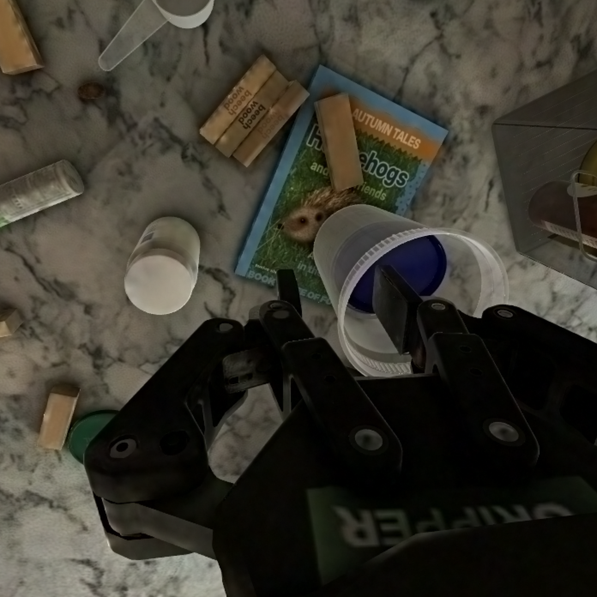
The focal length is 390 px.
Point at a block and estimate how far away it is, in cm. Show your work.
Location: (254, 108)
Endpoints: (220, 151), (282, 75)
Apparent span = sqrt((282 - 220)**2 + (151 - 75)**2) = 98 px
Actual span ~ 7.5 cm
Distance = focal length * actual span / apparent span = 390 * 7.5 / 98 = 29.8 cm
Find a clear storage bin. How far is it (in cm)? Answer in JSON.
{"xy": [537, 141], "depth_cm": 31.5}
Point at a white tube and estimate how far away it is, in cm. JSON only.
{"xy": [16, 200], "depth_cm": 30.2}
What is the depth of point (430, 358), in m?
0.11
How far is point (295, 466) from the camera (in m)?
0.07
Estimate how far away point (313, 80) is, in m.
0.32
